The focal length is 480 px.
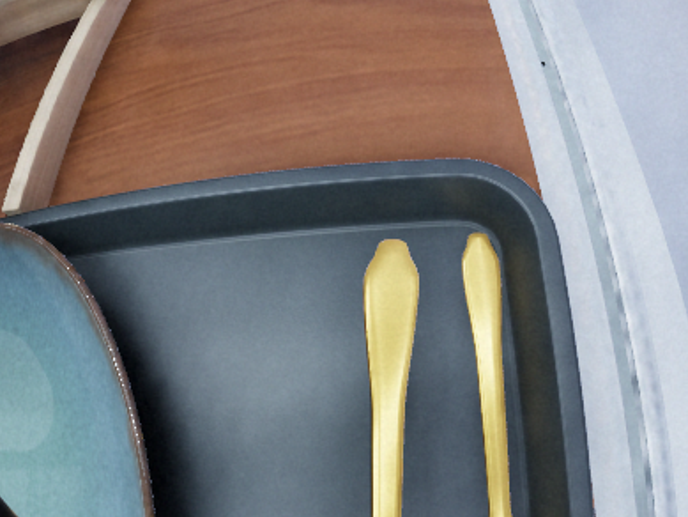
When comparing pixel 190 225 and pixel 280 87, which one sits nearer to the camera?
pixel 190 225

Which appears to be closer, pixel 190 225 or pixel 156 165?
pixel 190 225

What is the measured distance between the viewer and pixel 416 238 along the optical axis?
6.65 inches

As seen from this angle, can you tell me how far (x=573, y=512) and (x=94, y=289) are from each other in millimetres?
194

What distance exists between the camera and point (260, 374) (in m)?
0.16

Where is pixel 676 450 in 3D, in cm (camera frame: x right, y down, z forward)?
(13.7, 8.0, 15.2)

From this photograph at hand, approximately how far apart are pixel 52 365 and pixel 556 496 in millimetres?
188

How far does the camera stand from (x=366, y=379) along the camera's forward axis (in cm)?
15.3

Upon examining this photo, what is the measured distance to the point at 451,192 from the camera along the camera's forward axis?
163mm

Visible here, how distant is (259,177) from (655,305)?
0.569ft

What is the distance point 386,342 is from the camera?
0.11 metres

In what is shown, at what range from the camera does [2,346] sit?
0.17 metres

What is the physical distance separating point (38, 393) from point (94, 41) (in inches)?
7.23

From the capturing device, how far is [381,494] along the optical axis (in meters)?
0.10

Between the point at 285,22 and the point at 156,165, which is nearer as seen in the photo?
the point at 156,165

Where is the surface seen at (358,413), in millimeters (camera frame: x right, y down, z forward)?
(4, 50, 150)

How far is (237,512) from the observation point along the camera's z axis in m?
0.14
